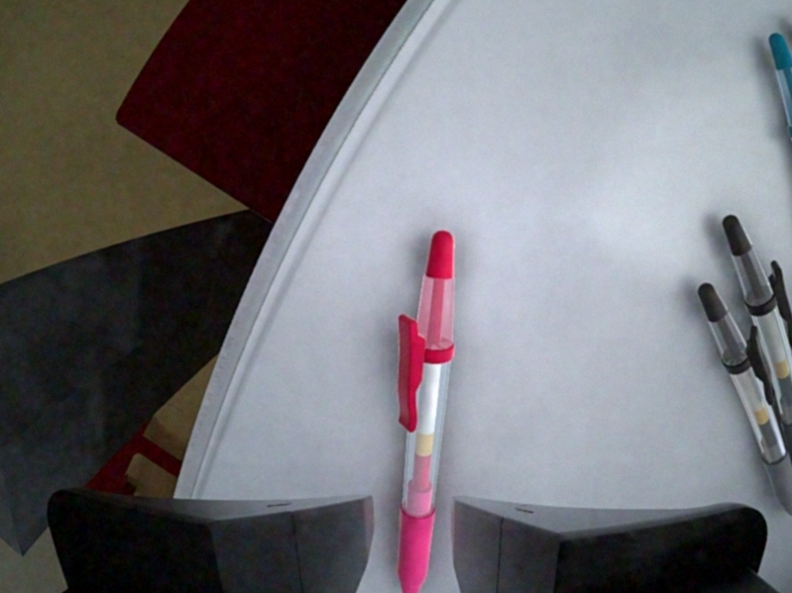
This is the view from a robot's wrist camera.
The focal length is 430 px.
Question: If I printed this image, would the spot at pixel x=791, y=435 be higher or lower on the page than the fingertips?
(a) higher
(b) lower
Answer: a

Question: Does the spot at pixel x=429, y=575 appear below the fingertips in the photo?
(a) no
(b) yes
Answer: b

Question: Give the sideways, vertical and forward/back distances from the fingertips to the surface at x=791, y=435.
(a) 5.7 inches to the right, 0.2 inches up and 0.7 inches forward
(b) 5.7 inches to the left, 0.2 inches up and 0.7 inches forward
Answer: a

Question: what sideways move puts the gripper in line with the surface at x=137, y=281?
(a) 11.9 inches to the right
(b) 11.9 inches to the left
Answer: b

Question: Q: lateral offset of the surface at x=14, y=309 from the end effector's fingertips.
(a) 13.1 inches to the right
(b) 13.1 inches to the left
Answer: b

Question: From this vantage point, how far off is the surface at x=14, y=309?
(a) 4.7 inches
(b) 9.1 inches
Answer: b

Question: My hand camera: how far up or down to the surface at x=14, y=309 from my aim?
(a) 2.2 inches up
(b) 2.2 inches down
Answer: a

